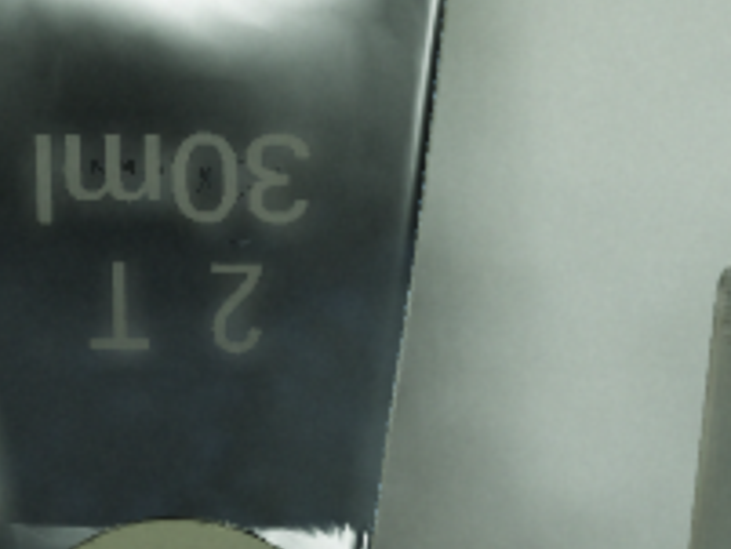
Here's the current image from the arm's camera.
<question>Estimate how far from the lens the spot at pixel (81, 503) is.</question>
<answer>5.2 inches</answer>
<question>Which one's nearer, the spot at pixel (16, 387) or the spot at pixel (580, 503)?</question>
<answer>the spot at pixel (16, 387)</answer>
<question>Guess how far the spot at pixel (205, 456) is from the lens.</question>
<answer>5.2 inches</answer>
<question>What distance separates the spot at pixel (703, 514) from the spot at pixel (198, 161)?</question>
<answer>1.2 inches</answer>
<question>distance from camera to the spot at pixel (703, 514)?</question>
<answer>4.4 inches</answer>
<question>Find out if the spot at pixel (292, 121) is farther than 8 inches from the camera
Write 1 for yes and 0 for no.</question>
<answer>0</answer>
